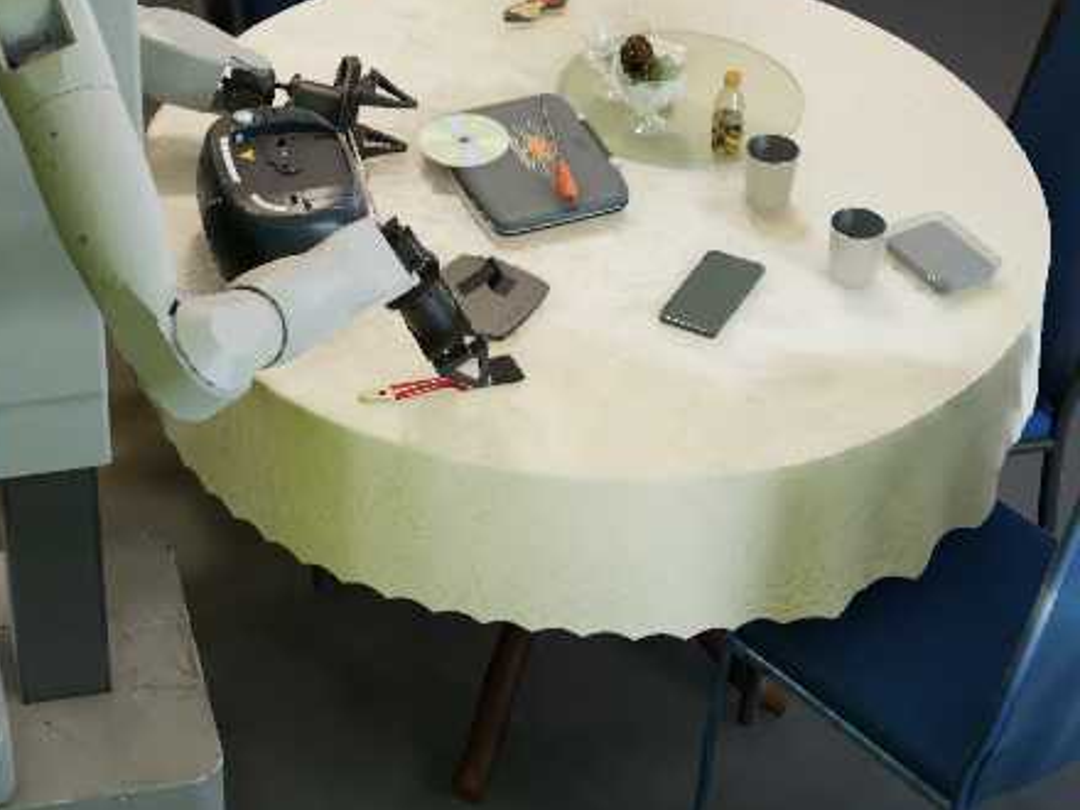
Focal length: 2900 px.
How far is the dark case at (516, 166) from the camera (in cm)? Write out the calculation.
Real size ≈ 20.5 cm
Opposite edges: (456, 181), (606, 146)
Size in the image = √((606 − 456)² + (181 − 146)²) = 154 px
Distance = focal length × real size / size in the image = 2900 × 20.5 / 154 = 386.0 cm
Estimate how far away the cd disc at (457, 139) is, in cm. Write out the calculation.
Real size ≈ 11.8 cm
Opposite edges: (420, 139), (509, 139)
Size in the image = 509 − 420 = 89 px
Distance = focal length × real size / size in the image = 2900 × 11.8 / 89 = 384.5 cm
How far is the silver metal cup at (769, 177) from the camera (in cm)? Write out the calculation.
Real size ≈ 10.3 cm
Opposite edges: (765, 213), (774, 135)
Size in the image = √((774 − 765)² + (213 − 135)²) = 79 px
Distance = focal length × real size / size in the image = 2900 × 10.3 / 79 = 378.1 cm
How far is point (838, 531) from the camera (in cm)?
346.5
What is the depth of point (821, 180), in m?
3.816
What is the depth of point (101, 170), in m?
2.933
